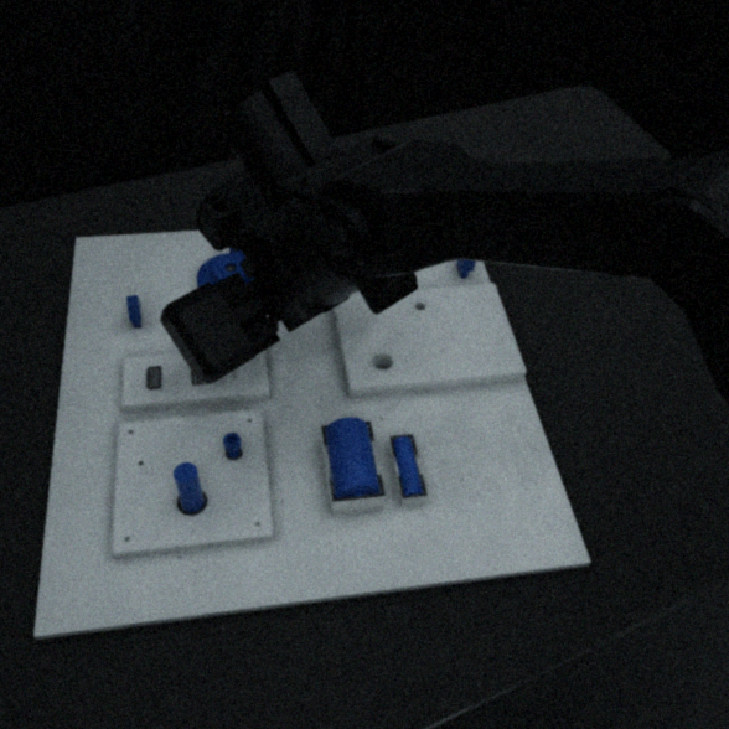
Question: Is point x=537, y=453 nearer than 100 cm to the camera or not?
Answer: Yes

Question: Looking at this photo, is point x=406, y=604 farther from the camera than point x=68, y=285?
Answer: No

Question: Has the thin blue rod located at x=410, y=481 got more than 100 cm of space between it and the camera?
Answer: No

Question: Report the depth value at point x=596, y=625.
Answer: Point x=596, y=625 sits about 53.0 cm away.

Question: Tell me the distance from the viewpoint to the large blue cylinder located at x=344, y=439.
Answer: Looks like 56.9 cm.

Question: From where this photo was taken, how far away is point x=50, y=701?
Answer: It's 48.1 cm away.

